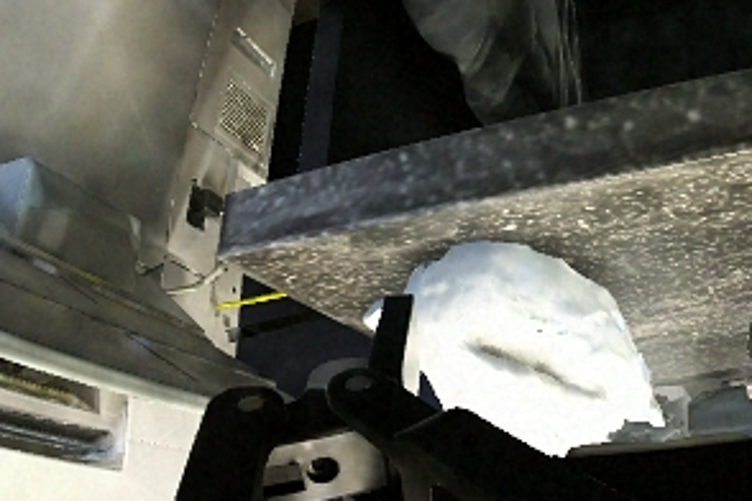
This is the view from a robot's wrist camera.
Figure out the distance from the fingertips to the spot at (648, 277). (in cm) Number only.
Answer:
16.2
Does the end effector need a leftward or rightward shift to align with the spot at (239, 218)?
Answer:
left
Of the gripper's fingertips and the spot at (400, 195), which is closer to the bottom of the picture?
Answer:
the gripper's fingertips
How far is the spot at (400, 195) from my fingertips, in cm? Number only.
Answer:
11.1
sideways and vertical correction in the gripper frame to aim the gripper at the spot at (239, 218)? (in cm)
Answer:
13.4 left; 1.7 down
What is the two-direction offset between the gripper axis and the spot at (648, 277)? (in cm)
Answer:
6.2 right; 5.3 down
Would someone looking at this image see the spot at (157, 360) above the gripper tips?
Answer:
no
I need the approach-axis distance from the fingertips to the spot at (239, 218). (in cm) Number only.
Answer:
12.5
